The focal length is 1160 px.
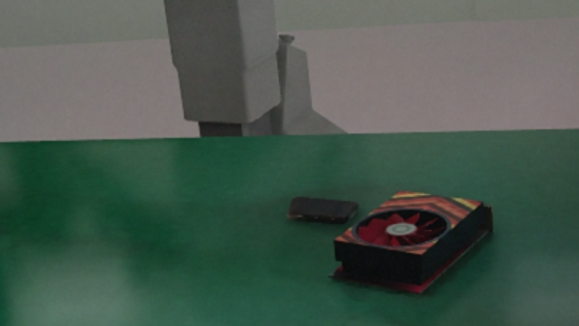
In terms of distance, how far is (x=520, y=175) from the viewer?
4.726 feet

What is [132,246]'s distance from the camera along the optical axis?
4.457ft

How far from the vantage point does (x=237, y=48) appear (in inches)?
93.41

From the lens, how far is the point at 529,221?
130.6 centimetres

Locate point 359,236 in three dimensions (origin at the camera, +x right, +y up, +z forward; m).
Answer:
(0.075, -0.078, 1.232)

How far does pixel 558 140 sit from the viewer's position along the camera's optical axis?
154.9 cm

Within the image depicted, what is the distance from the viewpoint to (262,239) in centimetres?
133.9

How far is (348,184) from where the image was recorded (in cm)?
147.5

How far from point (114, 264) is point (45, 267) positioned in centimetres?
8.2

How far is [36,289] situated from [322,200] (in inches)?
14.06

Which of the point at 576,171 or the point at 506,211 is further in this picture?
the point at 576,171

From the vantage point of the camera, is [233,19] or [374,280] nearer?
[374,280]

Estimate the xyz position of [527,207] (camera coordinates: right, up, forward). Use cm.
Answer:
(27.5, -5.1, 134.5)

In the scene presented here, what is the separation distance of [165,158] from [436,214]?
20.68 inches

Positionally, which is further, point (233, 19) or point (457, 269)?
point (233, 19)

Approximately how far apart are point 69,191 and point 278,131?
1.138 m

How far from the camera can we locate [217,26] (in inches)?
93.52
